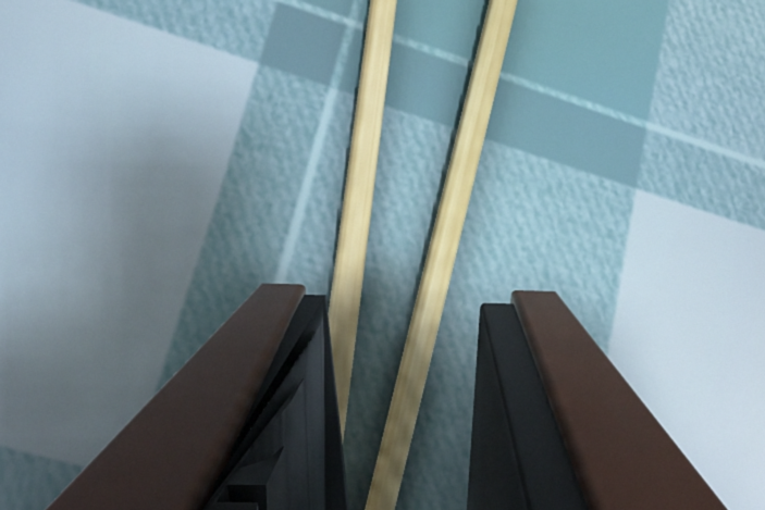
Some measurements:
Prompt: Depth to the chopstick at x=448, y=248, please.
1. 21.4 centimeters
2. 11.2 centimeters
Response: 2

Prompt: The spot at x=365, y=117 - up or down from the gripper axis in the wrist image?
1. down
2. up
Response: 2

Prompt: In the approach direction, what's the distance between the fingertips and the spot at x=365, y=117?
1. 6.0 centimeters
2. 9.2 centimeters
3. 3.9 centimeters
Response: 1

Prompt: Tell me whether the spot at x=500, y=33 is left or right of the end effector.
1. left
2. right
Response: 2

Prompt: Quick one: lateral offset from the jaws to the chopstick at x=448, y=248?
Response: right by 0.6 centimeters

Prompt: Lateral shift needed to align the end effector with the spot at x=365, y=117?
Response: left by 0.8 centimeters

